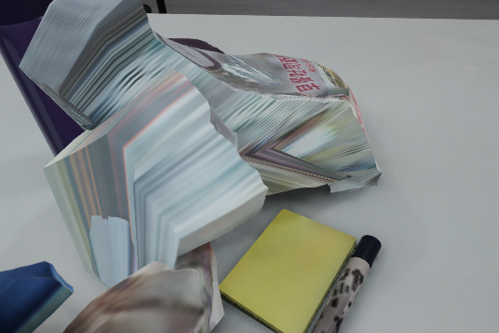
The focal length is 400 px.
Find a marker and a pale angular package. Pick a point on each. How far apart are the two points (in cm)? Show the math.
Marker: pixel (323, 327), depth ≈ 27.0 cm
Pale angular package: pixel (147, 212), depth ≈ 22.7 cm
Gap in the image plane ≈ 14.0 cm
Depth gap = 27.0 - 22.7 = 4.3 cm
Straight-line distance = √(gap in the image plane² + depth gap²) = √(14.0² + 4.3²) = 14.6 cm
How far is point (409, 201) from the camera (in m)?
0.356
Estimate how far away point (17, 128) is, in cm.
54.5
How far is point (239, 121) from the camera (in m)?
0.274
